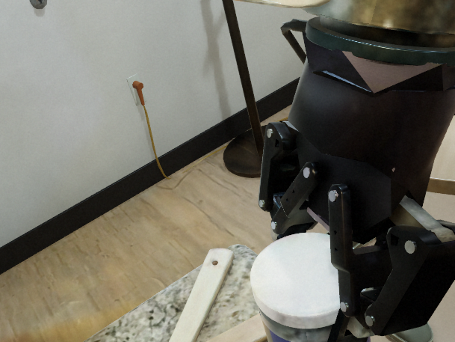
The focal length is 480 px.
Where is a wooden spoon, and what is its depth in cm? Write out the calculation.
Location: (179, 340)
Edges: (186, 302), (209, 312)
Span in the image = √((209 - 186)² + (312 - 302)²) = 25 px
True span ≈ 2.4 cm
Distance from the camera = focal length × true span / span in the image = 480 × 2.4 / 25 = 46.1 cm
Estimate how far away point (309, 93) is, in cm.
21.8
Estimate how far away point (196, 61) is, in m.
2.05
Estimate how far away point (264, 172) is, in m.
0.31
